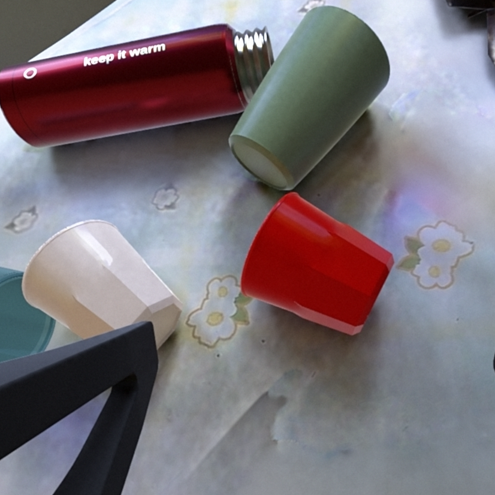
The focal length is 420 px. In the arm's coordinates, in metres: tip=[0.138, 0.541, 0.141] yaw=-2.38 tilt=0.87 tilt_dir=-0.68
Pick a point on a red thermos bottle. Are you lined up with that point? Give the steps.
Red thermos bottle: at (214, 66)
Where the gripper would land if lowered straight down: (346, 409)
Offset right in the image ≈ -0.074 m
Offset up in the image ≈ 0.218 m
Image right, in the arm's axes = (cos(yaw), sin(yaw)) = (cos(-2.38), sin(-2.38)) = (-0.724, -0.690)
Image up, in the arm's axes = (-sin(yaw), cos(yaw)) = (0.690, -0.724)
Move = offset right × image right + offset up × image up = -0.074 × (-0.724, -0.690) + 0.218 × (0.690, -0.724) = (0.204, -0.107) m
Target = tip + move = (0.138, 0.541) + (0.204, -0.107) = (0.342, 0.434) m
Distance to move = √(0.204² + (-0.107)²) = 0.230 m
Lined up (within 0.02 m)? 0.230 ≥ 0.02, so no
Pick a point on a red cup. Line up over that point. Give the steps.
Red cup: at (313, 246)
Where the gripper would land if lowered straight down: (346, 409)
Offset right in the image ≈ -0.009 m
Offset up in the image ≈ 0.070 m
Image right, in the arm's axes = (cos(yaw), sin(yaw)) = (cos(-2.38), sin(-2.38)) = (-0.724, -0.690)
Image up, in the arm's axes = (-sin(yaw), cos(yaw)) = (0.690, -0.724)
Move = offset right × image right + offset up × image up = -0.009 × (-0.724, -0.690) + 0.070 × (0.690, -0.724) = (0.055, -0.044) m
Target = tip + move = (0.138, 0.541) + (0.055, -0.044) = (0.193, 0.497) m
Distance to move = √(0.055² + (-0.044)²) = 0.070 m
Lined up already (within 0.02 m)? 0.070 ≥ 0.02, so no
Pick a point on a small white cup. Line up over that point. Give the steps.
Small white cup: at (118, 290)
Where the gripper would land if lowered straight down: (346, 409)
Offset right in the image ≈ -0.114 m
Offset up in the image ≈ 0.056 m
Image right, in the arm's axes = (cos(yaw), sin(yaw)) = (cos(-2.38), sin(-2.38)) = (-0.724, -0.690)
Image up, in the arm's axes = (-sin(yaw), cos(yaw)) = (0.690, -0.724)
Move = offset right × image right + offset up × image up = -0.114 × (-0.724, -0.690) + 0.056 × (0.690, -0.724) = (0.121, 0.038) m
Target = tip + move = (0.138, 0.541) + (0.121, 0.038) = (0.259, 0.579) m
Distance to move = √(0.121² + 0.038²) = 0.127 m
Lined up already (within 0.02 m)? 0.127 ≥ 0.02, so no
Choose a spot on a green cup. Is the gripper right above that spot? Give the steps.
Green cup: at (289, 118)
Where the gripper would land if lowered straight down: (346, 409)
Offset right in the image ≈ -0.022 m
Offset up in the image ≈ 0.159 m
Image right, in the arm's axes = (cos(yaw), sin(yaw)) = (cos(-2.38), sin(-2.38)) = (-0.724, -0.690)
Image up, in the arm's axes = (-sin(yaw), cos(yaw)) = (0.690, -0.724)
Move = offset right × image right + offset up × image up = -0.022 × (-0.724, -0.690) + 0.159 × (0.690, -0.724) = (0.126, -0.100) m
Target = tip + move = (0.138, 0.541) + (0.126, -0.100) = (0.264, 0.441) m
Distance to move = √(0.126² + (-0.100)²) = 0.161 m
Lined up (within 0.02 m)? 0.161 ≥ 0.02, so no
